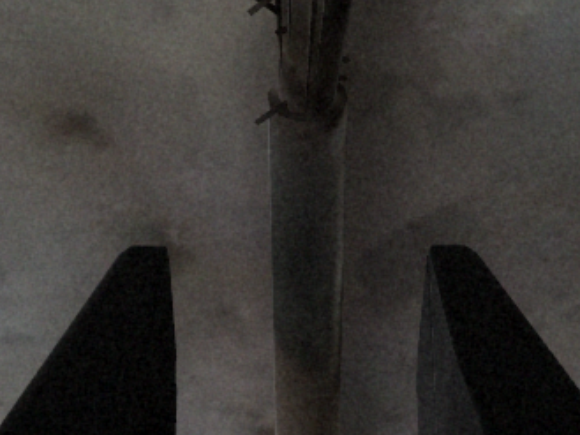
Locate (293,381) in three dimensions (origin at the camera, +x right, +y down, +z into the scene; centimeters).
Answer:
(0.0, 1.3, 11.8)

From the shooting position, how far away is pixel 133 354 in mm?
86

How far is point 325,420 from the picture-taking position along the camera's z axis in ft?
0.40

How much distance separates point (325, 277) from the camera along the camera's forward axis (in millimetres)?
110

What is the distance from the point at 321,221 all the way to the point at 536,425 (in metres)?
0.03

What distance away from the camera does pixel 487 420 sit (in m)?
0.08

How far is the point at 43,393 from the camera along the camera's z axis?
8.2 centimetres

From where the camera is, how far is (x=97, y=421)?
0.258 feet

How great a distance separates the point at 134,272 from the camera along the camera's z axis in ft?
0.32

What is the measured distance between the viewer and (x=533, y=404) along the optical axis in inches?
3.17

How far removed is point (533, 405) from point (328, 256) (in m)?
0.03

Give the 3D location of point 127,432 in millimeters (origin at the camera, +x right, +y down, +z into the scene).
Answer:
(-9, 12, 80)

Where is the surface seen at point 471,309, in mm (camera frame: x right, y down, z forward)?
(11, 6, 92)

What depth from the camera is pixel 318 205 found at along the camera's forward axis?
0.10 m
